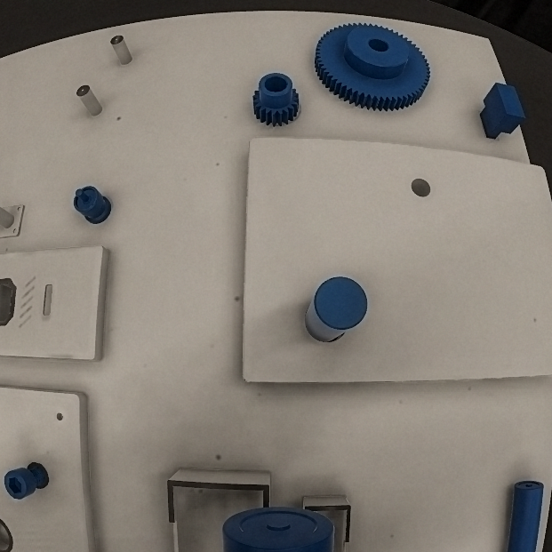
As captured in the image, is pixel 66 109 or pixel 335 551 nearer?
pixel 335 551

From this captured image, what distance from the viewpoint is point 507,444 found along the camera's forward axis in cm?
14.8

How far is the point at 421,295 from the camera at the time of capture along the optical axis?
0.496 feet

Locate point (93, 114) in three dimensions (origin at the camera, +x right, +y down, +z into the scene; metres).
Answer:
(-0.099, -0.092, 0.189)

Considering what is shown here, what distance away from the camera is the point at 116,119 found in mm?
190

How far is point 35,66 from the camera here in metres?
0.205

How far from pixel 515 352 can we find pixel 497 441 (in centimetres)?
4.3

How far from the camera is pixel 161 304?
165 mm

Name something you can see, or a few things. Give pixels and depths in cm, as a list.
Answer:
- small blue peg (26, 485): 12.0 cm
- wide blue plug (505, 120): 16.5 cm
- large blue disc gear (394, 82): 18.3 cm
- thin blue battery cylinder (527, 504): 12.8 cm

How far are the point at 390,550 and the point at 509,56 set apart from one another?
311mm

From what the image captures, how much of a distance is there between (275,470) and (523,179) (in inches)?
7.10

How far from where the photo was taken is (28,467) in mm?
138

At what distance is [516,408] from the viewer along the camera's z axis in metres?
0.152

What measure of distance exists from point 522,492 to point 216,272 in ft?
0.561

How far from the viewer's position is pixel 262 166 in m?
0.165

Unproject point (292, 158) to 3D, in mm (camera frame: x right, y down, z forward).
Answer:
(7, -51, 166)

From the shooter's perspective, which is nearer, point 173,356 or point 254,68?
point 173,356

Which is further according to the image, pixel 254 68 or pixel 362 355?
pixel 254 68
